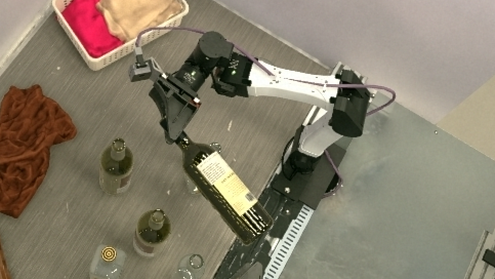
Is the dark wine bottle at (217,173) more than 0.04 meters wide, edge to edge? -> yes
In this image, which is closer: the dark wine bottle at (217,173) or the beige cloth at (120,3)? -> dark wine bottle
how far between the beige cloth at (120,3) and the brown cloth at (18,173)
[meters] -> 0.5
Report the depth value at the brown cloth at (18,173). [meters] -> 1.8
